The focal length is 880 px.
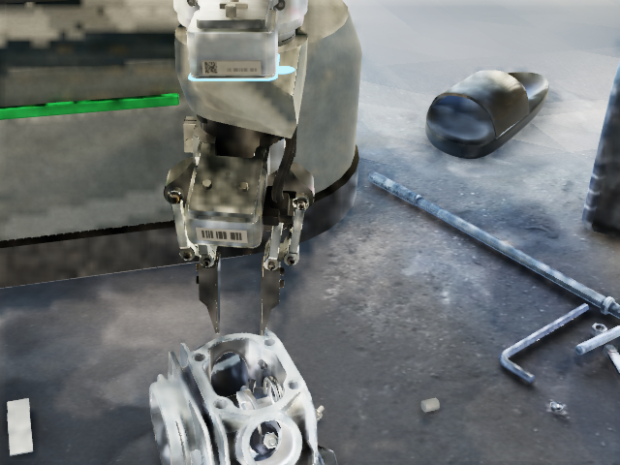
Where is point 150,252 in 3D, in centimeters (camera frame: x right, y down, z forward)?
(-14.4, 1.8, 79.9)

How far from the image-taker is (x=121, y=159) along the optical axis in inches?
29.49

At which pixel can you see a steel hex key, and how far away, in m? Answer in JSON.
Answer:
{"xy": [542, 333], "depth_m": 0.823}

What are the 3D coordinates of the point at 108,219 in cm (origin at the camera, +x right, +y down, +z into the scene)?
(-17.6, -1.1, 77.4)

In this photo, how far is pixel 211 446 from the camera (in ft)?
1.932

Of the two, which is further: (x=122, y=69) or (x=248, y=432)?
(x=122, y=69)

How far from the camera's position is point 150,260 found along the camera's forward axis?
31.63 inches

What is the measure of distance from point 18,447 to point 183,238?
0.826 ft

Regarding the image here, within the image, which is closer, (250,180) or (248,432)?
(250,180)

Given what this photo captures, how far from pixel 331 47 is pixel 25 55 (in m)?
0.269

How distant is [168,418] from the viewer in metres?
0.601

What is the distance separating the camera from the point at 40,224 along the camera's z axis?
756 millimetres

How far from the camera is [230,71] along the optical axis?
16.59 inches

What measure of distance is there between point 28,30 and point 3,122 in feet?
0.272

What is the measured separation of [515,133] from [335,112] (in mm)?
463

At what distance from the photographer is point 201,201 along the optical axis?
47.8 centimetres

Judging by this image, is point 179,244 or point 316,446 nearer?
point 179,244

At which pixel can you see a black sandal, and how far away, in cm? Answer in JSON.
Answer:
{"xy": [456, 121], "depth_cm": 119.3}

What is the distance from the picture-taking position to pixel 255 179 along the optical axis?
0.487 m
